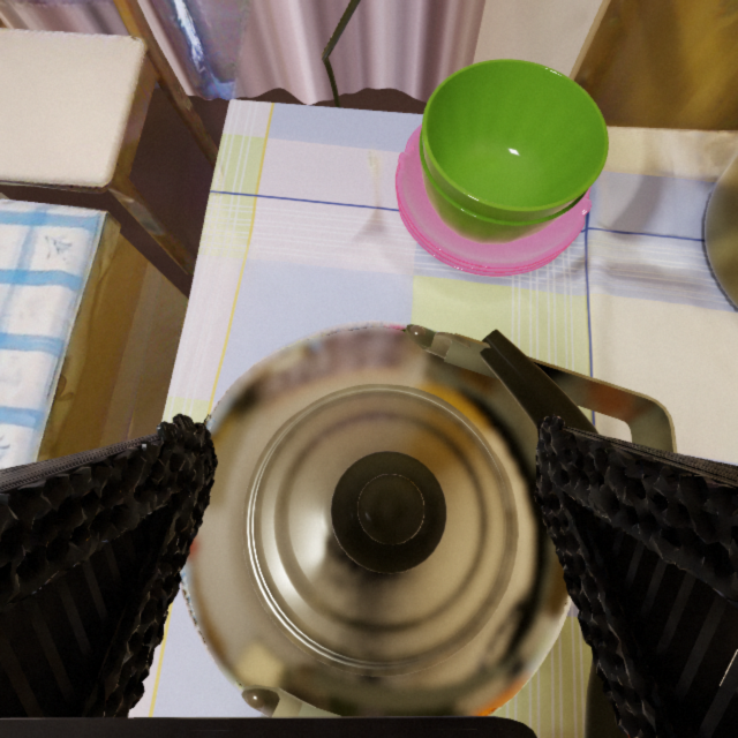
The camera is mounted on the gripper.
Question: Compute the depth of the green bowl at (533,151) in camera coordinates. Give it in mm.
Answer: Approx. 406 mm.

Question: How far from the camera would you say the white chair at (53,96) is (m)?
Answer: Approx. 0.909 m.

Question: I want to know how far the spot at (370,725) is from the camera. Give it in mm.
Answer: Approx. 20 mm.

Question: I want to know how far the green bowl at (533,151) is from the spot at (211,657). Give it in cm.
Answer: Approx. 46.1 cm.

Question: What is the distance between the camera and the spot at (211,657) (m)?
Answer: Approx. 0.193 m.

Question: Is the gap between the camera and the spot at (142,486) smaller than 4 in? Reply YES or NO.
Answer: YES.

